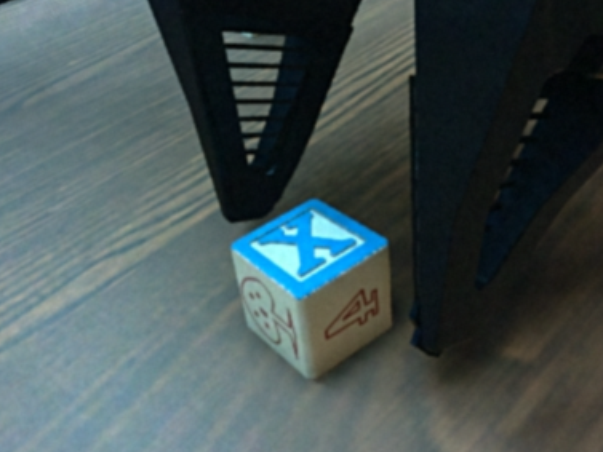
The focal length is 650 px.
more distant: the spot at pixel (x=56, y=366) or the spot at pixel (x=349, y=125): the spot at pixel (x=349, y=125)
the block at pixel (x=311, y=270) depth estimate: 15.9 centimeters
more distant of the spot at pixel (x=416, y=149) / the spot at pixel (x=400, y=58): the spot at pixel (x=400, y=58)
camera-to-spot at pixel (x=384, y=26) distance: 36.6 centimeters
